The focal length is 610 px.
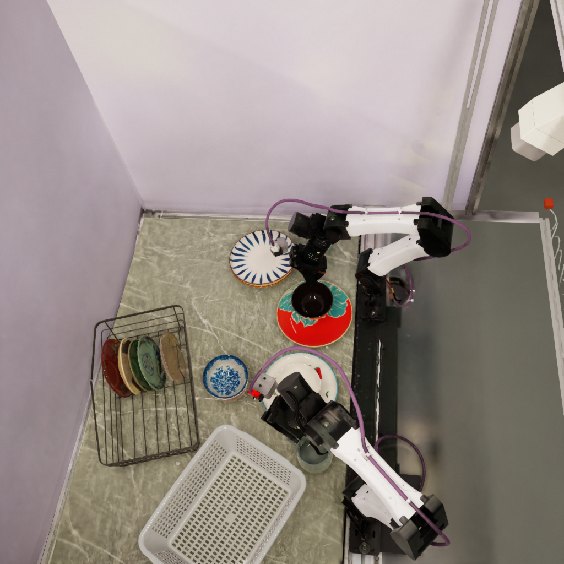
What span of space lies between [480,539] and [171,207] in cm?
136.6

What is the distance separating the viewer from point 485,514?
4.716ft

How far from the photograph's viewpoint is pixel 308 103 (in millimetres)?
1575

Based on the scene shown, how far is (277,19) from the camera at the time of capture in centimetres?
135.8

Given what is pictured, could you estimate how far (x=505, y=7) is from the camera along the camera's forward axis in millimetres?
1288

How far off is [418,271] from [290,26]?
0.788 meters

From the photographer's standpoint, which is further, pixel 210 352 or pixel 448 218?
pixel 210 352

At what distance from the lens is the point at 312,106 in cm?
158.1

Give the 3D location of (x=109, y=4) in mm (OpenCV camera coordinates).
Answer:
(-386, -623, 1357)

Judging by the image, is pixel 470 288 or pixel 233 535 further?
pixel 470 288

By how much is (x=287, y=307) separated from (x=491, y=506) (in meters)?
0.737

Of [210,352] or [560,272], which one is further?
[560,272]

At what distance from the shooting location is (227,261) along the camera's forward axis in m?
1.871

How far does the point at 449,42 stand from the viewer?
1375mm

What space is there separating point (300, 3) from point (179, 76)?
378 mm

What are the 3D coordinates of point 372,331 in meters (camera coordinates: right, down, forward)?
(0.254, 0.139, 1.707)

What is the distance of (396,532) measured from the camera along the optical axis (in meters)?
1.065
